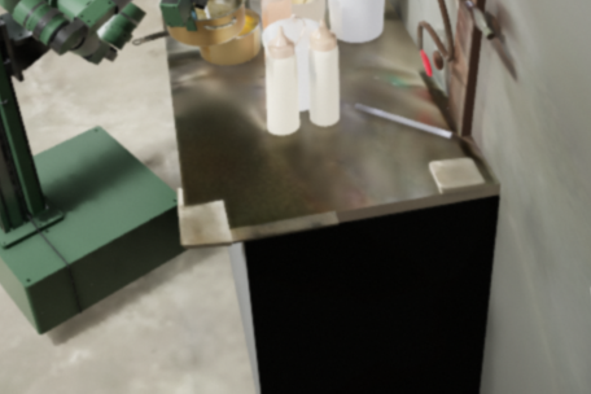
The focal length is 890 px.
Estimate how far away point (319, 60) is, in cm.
198.2
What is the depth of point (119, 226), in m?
2.548
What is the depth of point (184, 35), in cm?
211.1
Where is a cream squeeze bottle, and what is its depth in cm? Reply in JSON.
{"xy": [328, 64], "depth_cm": 198.7}
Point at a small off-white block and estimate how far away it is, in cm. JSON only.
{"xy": [446, 176], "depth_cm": 189.5}
